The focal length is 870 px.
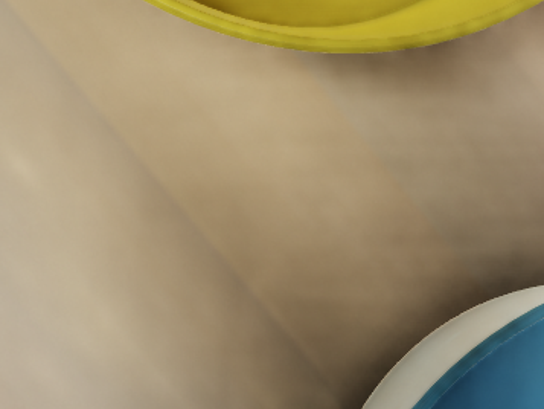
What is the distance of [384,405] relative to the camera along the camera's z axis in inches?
5.73

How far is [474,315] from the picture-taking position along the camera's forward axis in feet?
0.51

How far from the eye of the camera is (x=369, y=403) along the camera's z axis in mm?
158

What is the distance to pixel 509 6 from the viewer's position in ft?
0.39

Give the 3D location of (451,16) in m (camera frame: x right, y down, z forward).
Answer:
(0.027, -0.028, 0.127)

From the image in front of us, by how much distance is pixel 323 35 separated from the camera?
0.12m

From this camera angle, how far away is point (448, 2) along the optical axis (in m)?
0.14

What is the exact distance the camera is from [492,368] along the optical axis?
6.54 inches

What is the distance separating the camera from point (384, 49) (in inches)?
4.67

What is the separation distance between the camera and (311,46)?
0.12 metres

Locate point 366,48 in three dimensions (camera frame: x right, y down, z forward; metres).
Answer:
(0.013, -0.021, 0.118)
